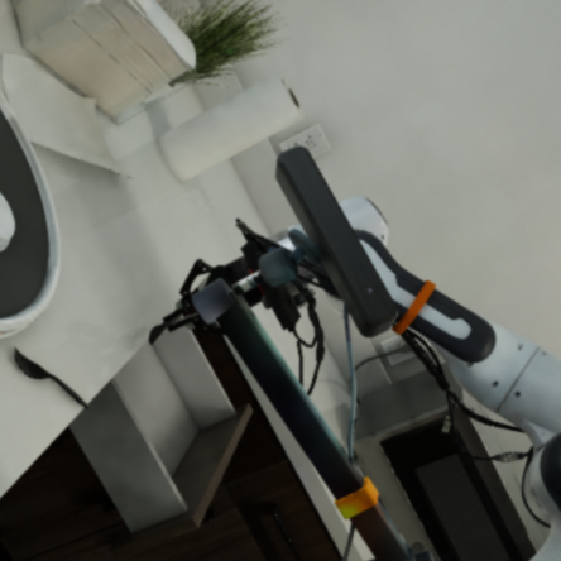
direct distance the white sheet near (x=37, y=113)–the spot at (x=109, y=514) (m)	0.98
est. distance the spot at (x=10, y=460) to the spot at (x=199, y=373) (m)	0.80
camera-to-white sheet near (x=37, y=113) distance (m)	1.29
less depth (the spot at (x=393, y=54) vs the spot at (x=199, y=373))	spot at (x=199, y=373)
